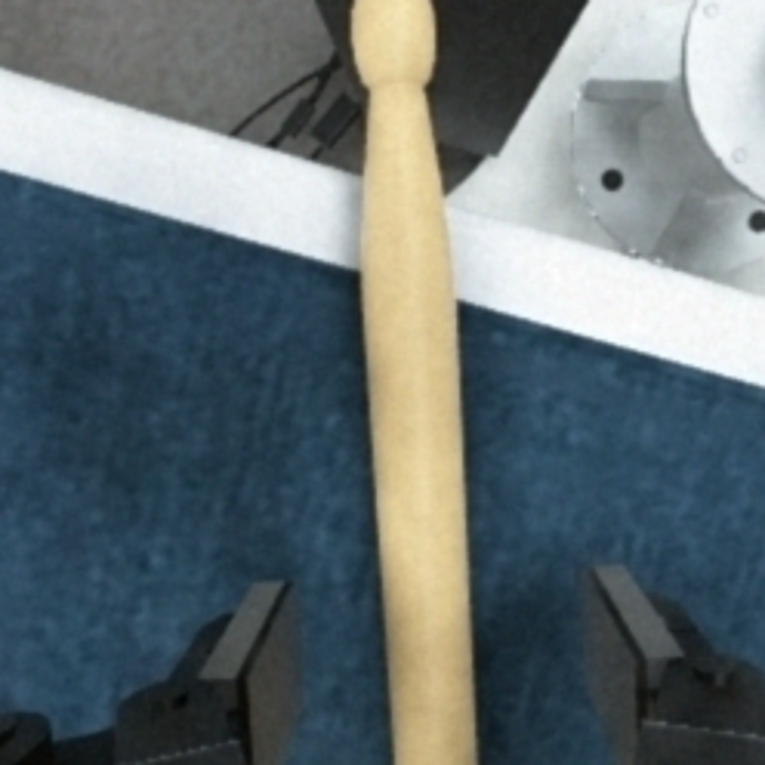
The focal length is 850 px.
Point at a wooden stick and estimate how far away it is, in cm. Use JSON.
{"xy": [414, 559], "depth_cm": 14.8}
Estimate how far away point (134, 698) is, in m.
0.103
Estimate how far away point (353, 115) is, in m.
0.845
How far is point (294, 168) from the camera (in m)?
0.167
